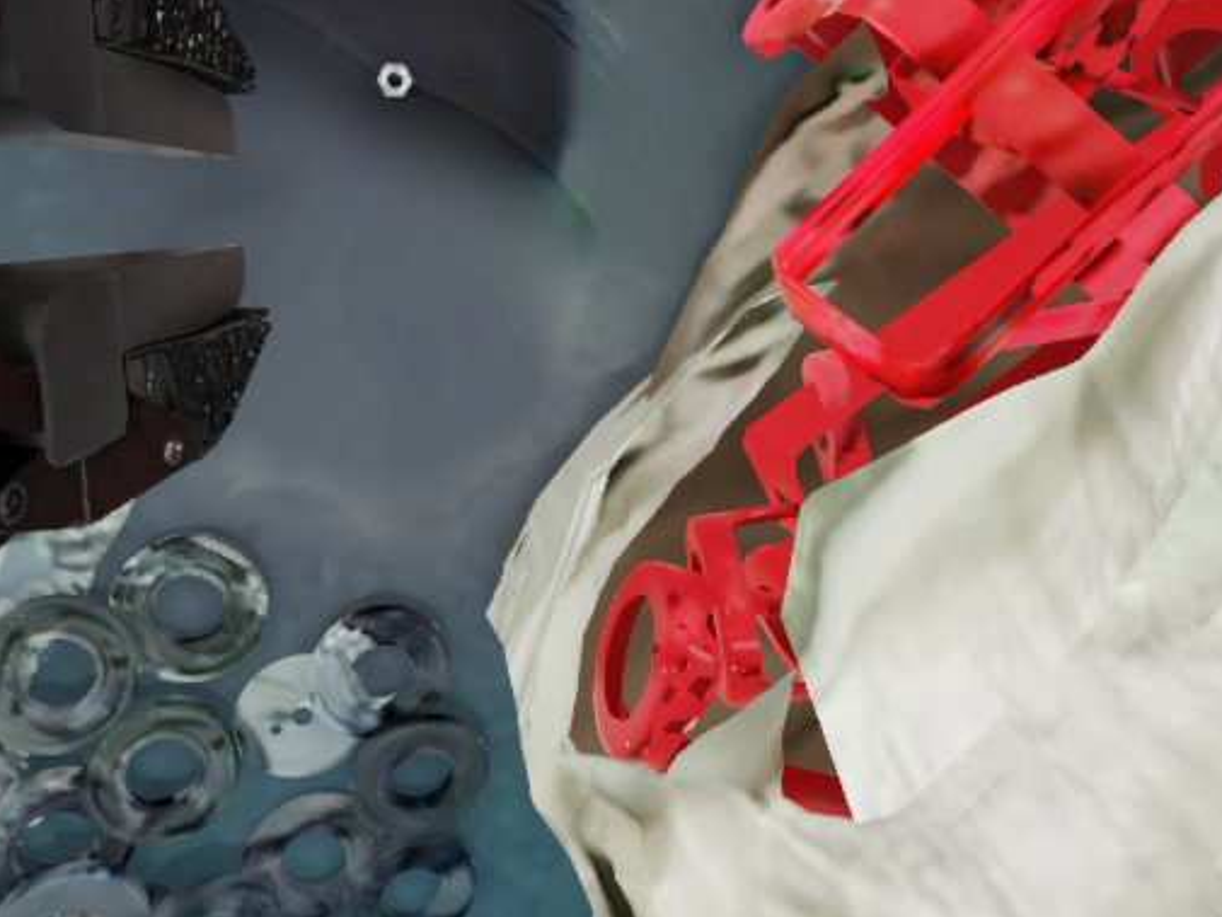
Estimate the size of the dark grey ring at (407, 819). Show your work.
Physical span ≈ 4.8 cm
Opposite edges: (351, 775), (488, 775)
Span in the image = 488 - 351 = 137 px
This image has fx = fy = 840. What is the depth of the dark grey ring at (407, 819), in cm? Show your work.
Depth = focal length * physical span / span in the image = 840 * 4.8 / 137 = 29.4 cm
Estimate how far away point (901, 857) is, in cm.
17.7
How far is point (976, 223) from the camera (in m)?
0.31
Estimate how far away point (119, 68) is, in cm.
13.3
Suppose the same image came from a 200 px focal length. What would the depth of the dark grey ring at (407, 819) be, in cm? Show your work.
Depth = focal length * physical span / span in the image = 200 * 4.8 / 137 = 7.0 cm
